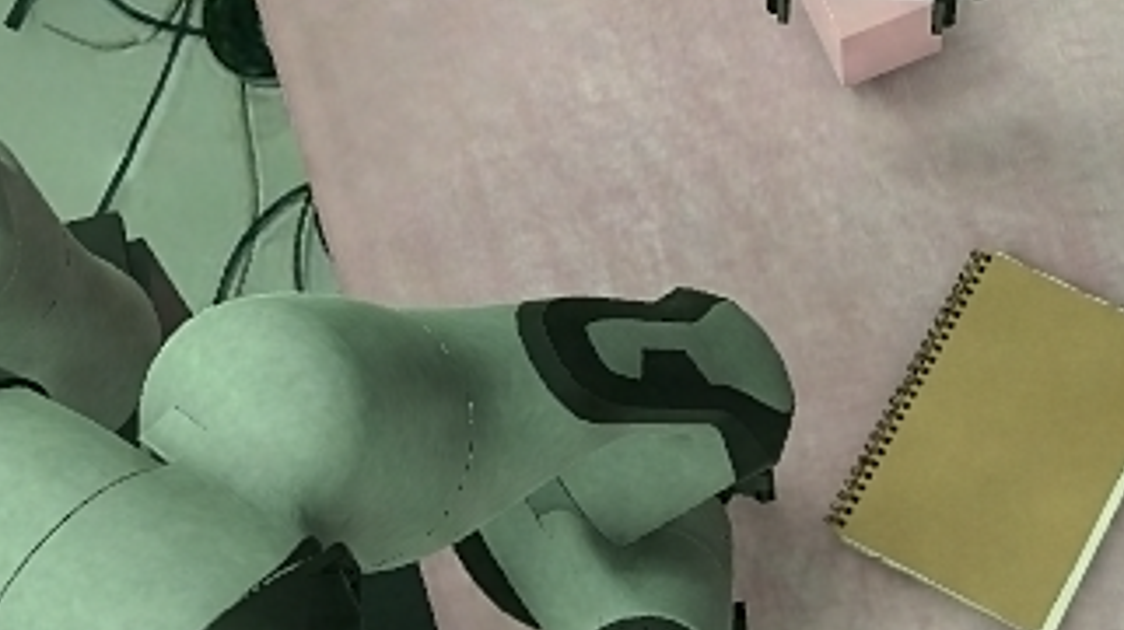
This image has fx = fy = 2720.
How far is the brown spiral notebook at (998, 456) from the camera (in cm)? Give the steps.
Real size ≈ 20.9 cm
Edge pixels: (934, 587), (1081, 292)
Apparent size = sqrt((1081 - 934)^2 + (587 - 292)^2) = 330 px
Depth = focal length * real size / apparent size = 2720 * 20.9 / 330 = 172.3 cm
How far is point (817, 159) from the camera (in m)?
1.719
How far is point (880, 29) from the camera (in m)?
1.685
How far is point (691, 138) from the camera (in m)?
1.724
